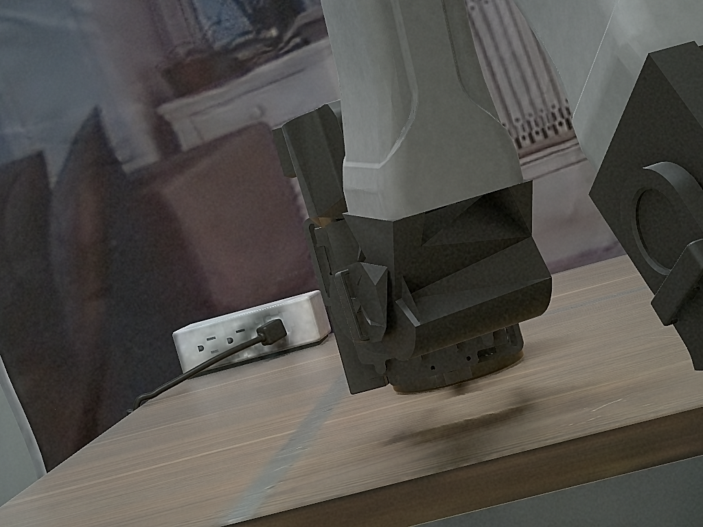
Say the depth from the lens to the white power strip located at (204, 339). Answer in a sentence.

The camera is separated from the white power strip located at (204, 339) by 1.41 metres.

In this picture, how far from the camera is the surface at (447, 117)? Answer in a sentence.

Looking through the camera, the surface at (447, 117) is about 0.60 metres away.

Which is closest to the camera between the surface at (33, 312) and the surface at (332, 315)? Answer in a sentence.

The surface at (33, 312) and the surface at (332, 315) differ in depth, and the closer of them is the surface at (332, 315).

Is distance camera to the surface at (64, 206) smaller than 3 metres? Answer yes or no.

yes

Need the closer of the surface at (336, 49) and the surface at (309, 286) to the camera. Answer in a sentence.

Between the surface at (336, 49) and the surface at (309, 286), the lens is nearest to the surface at (336, 49).

